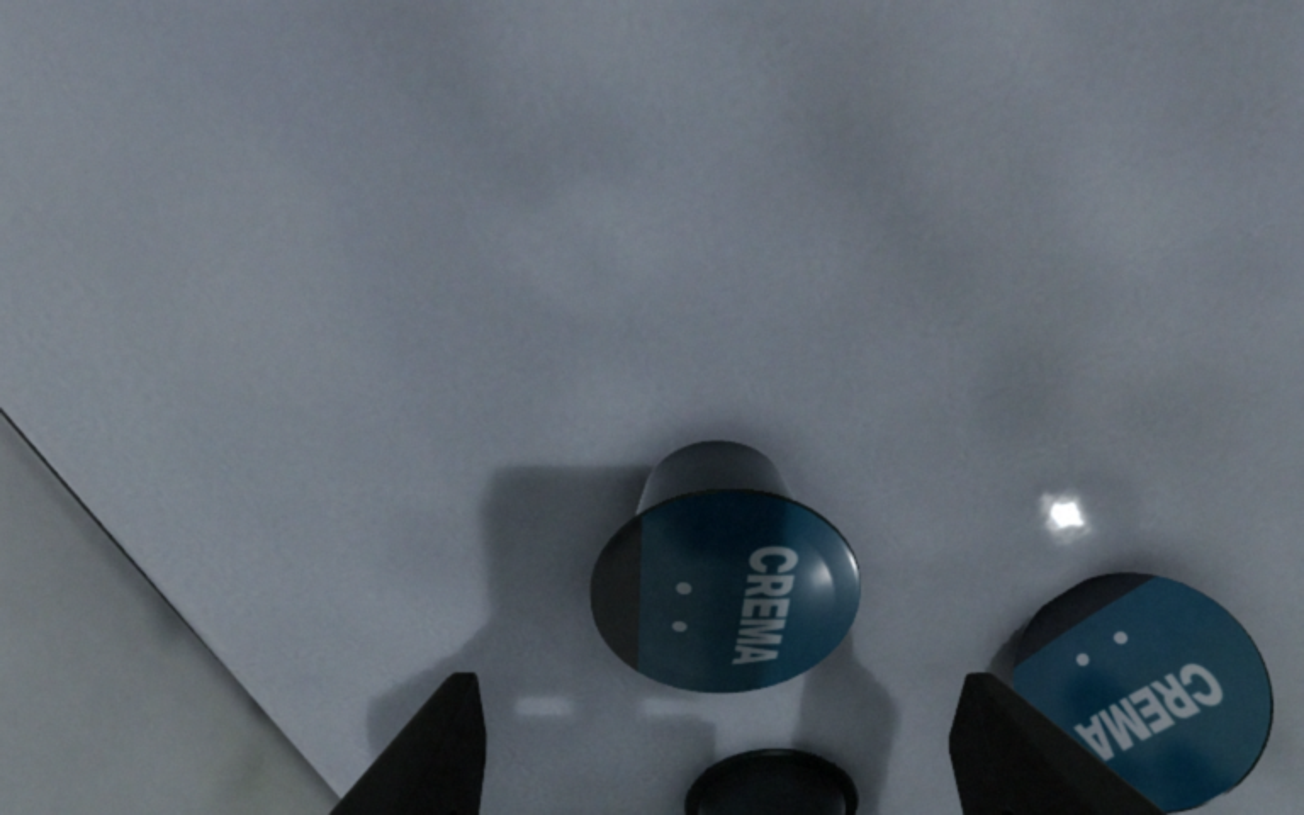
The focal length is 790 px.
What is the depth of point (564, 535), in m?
0.14
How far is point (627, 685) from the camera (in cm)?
16.1
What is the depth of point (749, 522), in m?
0.11
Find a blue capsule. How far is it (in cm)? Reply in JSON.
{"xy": [705, 513], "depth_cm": 10.5}
